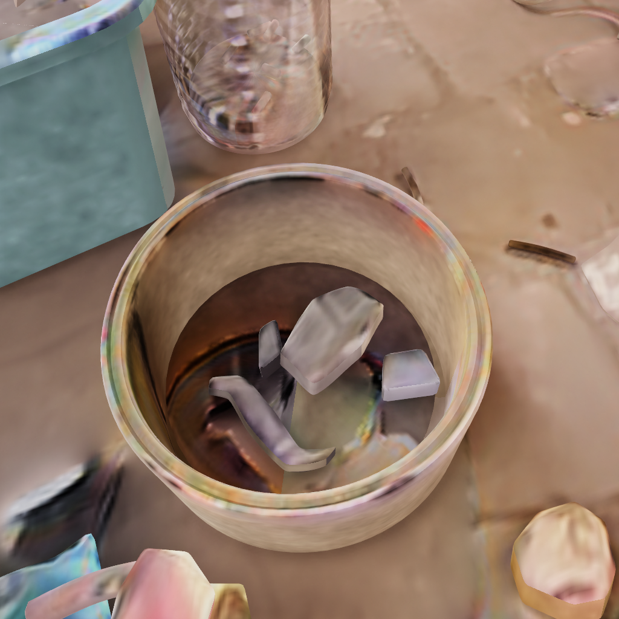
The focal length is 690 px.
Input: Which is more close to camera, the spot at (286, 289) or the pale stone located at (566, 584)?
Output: The pale stone located at (566, 584).
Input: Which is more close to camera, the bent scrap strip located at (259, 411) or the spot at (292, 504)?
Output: The spot at (292, 504).
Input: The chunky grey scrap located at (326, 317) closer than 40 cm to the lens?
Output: Yes.
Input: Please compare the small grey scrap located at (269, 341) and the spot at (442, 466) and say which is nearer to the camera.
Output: The spot at (442, 466).
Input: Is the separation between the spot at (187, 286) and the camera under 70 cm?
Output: Yes.
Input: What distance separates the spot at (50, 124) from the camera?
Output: About 30.5 cm.
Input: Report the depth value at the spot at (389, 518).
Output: About 29.0 cm.
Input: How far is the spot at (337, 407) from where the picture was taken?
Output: About 32.0 cm.
